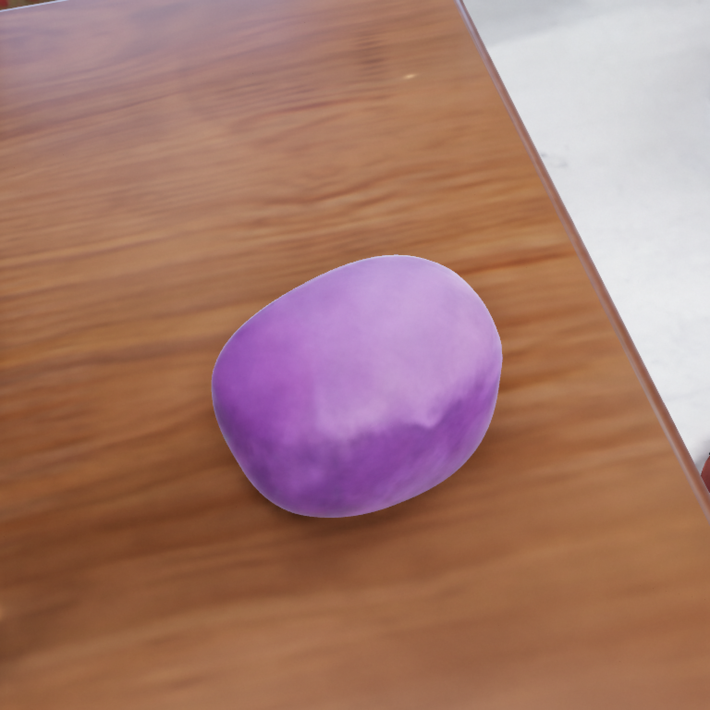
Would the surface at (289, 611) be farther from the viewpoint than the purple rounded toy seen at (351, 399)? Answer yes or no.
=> yes
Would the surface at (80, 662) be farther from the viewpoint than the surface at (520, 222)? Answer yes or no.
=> no
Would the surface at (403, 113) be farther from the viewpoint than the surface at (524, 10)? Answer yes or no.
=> no
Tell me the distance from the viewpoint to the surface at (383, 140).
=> around 0.231 meters
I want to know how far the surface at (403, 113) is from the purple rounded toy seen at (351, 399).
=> around 0.155 meters
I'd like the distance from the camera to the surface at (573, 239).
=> around 0.205 meters
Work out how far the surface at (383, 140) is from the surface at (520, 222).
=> around 0.061 meters
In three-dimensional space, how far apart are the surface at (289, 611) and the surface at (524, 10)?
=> around 1.619 meters
